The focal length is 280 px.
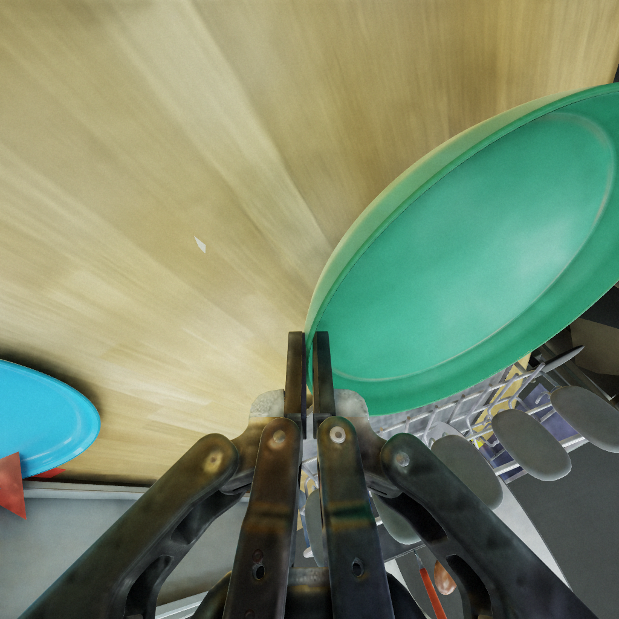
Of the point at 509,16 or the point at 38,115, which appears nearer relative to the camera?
the point at 38,115

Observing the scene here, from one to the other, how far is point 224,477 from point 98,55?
13.7cm

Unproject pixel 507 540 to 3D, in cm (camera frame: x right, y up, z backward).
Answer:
(4.7, -5.5, -6.7)

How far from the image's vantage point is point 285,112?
0.117m

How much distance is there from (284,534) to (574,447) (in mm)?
401

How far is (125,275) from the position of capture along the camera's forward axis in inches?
5.78

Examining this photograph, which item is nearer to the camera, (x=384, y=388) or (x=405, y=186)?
(x=405, y=186)

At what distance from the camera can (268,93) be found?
0.366 ft

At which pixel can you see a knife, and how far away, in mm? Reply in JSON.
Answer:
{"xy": [438, 614], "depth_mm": 394}

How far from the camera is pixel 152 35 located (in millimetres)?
92

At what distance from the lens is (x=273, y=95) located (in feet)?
0.369

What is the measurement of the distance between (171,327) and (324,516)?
149 millimetres

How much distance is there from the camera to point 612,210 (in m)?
0.141

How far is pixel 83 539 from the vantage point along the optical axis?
0.256 meters

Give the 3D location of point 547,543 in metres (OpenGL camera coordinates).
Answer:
(0.681, -0.669, -0.804)

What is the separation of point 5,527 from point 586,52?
483 millimetres

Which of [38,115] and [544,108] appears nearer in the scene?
[544,108]

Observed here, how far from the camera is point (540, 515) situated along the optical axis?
0.838 meters
